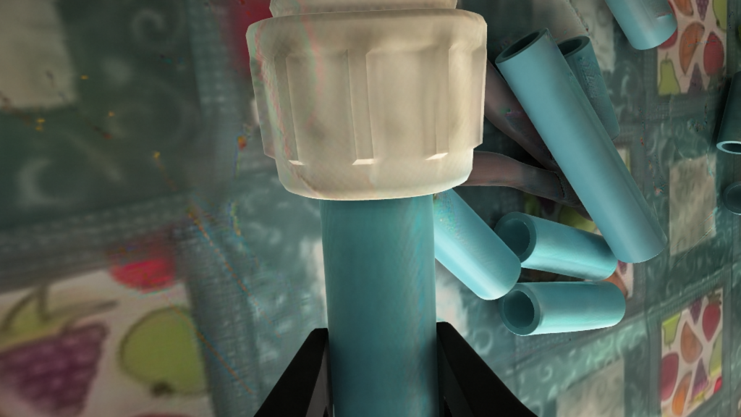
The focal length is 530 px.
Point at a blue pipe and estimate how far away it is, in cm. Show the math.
Location: (573, 141)
Endpoints: (517, 39), (649, 259)
Span in pixels = √((649 - 517)² + (259 - 39)²) = 257 px
Real span ≈ 10.2 cm
Distance from the camera = focal length × real span / span in pixels = 530 × 10.2 / 257 = 21.0 cm
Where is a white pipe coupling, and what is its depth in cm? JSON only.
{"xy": [366, 112], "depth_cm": 7.6}
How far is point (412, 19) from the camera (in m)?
0.07
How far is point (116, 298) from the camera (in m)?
0.13
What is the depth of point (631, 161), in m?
0.27
